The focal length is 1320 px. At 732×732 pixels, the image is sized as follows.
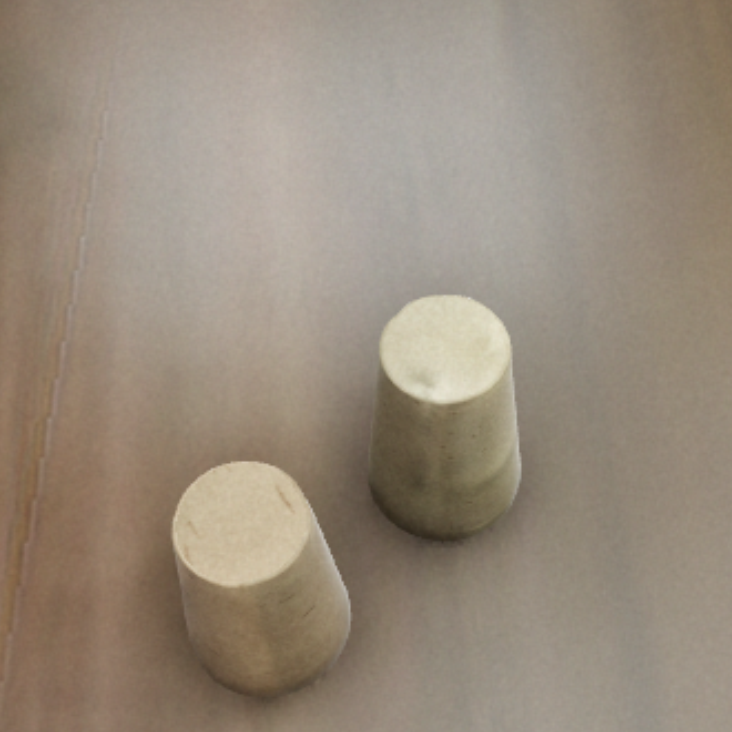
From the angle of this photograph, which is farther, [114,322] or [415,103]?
[415,103]

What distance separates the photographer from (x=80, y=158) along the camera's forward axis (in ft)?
0.720

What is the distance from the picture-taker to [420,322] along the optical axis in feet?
0.524

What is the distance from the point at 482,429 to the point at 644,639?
38 millimetres

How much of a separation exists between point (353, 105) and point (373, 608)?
3.54 inches

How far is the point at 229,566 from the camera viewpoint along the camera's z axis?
0.146m

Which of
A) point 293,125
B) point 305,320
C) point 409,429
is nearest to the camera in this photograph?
point 409,429

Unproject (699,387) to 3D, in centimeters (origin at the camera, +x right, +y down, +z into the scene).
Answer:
(4.9, 0.3, 19.1)

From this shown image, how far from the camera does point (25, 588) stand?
0.179 m

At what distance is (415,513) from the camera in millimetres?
174

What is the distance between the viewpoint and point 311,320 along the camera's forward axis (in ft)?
0.657

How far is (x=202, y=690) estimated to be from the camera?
17.0cm

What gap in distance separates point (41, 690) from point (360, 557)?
0.045 meters

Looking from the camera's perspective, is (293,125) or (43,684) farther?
(293,125)

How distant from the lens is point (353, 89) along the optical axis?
0.225m

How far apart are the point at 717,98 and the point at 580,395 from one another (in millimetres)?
63

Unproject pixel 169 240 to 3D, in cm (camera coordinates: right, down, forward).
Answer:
(-3.1, -2.0, 21.0)
